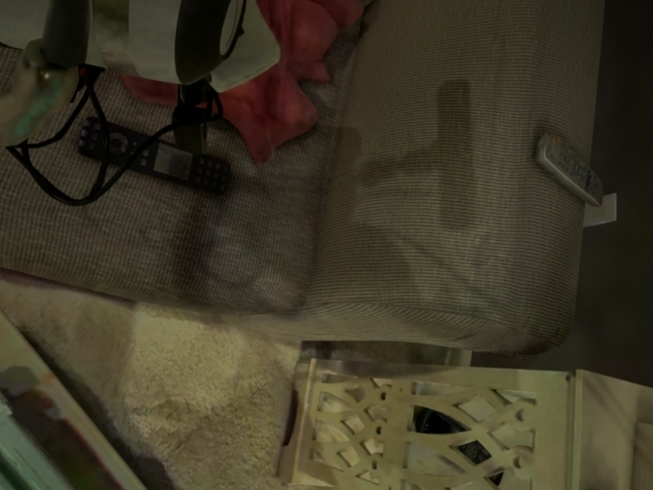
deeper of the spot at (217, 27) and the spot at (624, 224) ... The spot at (624, 224)
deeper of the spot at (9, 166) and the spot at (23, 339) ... The spot at (9, 166)
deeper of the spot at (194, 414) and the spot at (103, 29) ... The spot at (194, 414)
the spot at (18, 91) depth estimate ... 12.1 cm
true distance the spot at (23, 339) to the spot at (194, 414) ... 81.5 cm
